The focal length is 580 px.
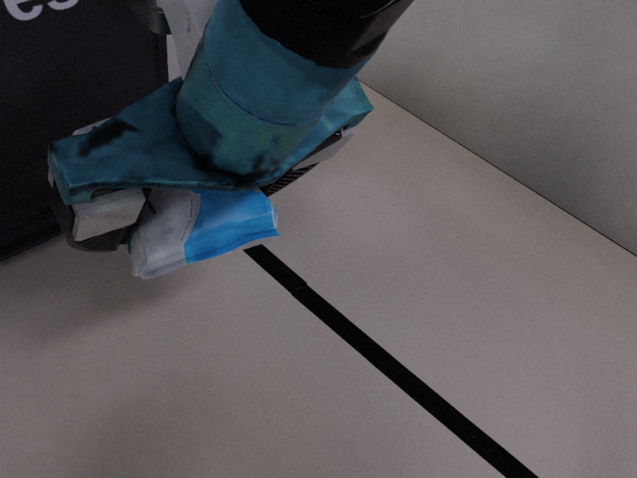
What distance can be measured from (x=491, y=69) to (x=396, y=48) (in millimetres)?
126

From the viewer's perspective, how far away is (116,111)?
1.537ft

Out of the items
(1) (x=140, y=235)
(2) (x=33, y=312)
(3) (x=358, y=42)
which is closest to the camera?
(3) (x=358, y=42)

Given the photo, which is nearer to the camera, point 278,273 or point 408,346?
point 408,346

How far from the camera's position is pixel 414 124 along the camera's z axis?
705 mm

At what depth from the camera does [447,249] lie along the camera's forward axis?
553 mm

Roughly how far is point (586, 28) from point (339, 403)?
412mm

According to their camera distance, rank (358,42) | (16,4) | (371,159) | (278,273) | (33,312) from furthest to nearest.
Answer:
1. (371,159)
2. (278,273)
3. (33,312)
4. (16,4)
5. (358,42)

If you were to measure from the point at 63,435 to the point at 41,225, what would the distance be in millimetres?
185

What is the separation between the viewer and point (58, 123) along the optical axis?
43.7 cm

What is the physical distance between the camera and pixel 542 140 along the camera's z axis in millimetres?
618

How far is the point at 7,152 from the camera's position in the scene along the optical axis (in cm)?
42.0

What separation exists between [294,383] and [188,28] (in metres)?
0.267

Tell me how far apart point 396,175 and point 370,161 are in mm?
33

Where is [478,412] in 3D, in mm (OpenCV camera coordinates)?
(119, 129, 430)

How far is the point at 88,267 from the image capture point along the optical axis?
18.32 inches

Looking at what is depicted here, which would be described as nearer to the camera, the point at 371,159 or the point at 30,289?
the point at 30,289

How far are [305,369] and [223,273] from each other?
0.110 m

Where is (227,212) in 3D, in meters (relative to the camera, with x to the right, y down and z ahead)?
(-0.054, -0.016, 0.351)

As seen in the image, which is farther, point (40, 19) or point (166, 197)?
point (40, 19)

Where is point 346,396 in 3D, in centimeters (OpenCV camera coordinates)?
(2.0, 11.4, 42.2)

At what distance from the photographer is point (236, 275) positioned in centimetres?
48.5

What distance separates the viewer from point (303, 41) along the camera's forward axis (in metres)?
0.185
